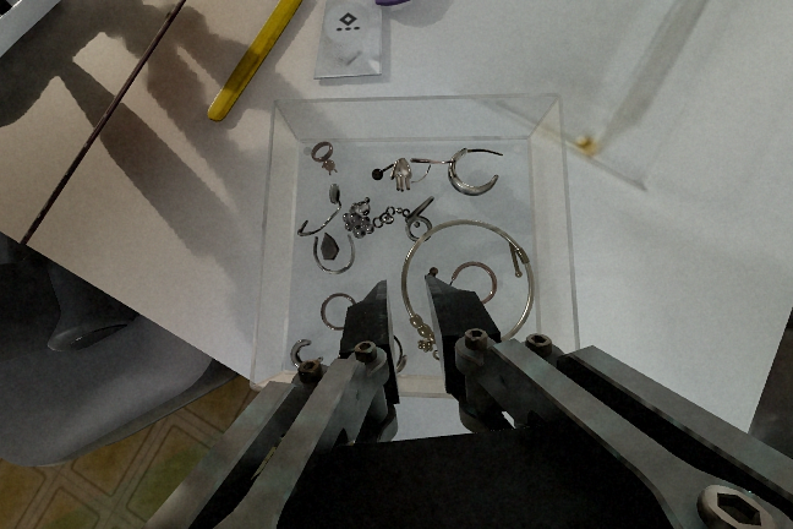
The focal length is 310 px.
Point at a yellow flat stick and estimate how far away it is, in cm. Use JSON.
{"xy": [274, 26], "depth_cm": 17.9}
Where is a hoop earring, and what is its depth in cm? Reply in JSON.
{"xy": [450, 170], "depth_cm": 15.2}
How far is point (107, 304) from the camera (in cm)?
62.0
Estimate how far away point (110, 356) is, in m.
0.654
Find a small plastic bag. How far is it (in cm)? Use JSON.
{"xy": [348, 18], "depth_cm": 17.8}
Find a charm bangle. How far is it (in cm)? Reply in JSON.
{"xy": [426, 333], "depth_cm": 14.1}
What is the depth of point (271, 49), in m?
0.179
